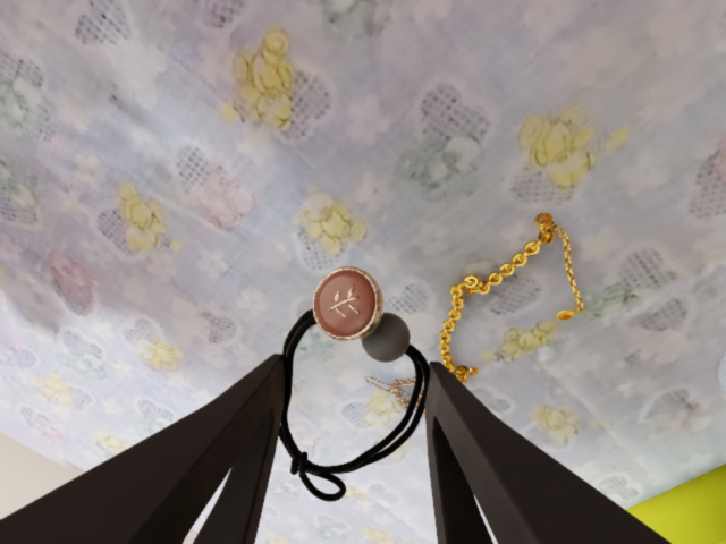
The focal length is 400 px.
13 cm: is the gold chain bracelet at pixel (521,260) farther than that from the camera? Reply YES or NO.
YES.

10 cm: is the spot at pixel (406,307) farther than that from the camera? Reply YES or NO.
YES.

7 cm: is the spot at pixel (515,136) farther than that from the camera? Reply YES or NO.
YES.

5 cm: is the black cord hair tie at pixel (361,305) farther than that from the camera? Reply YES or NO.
YES.

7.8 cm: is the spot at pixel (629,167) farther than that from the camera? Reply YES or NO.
YES.

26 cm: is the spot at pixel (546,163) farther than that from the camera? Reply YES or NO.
NO.

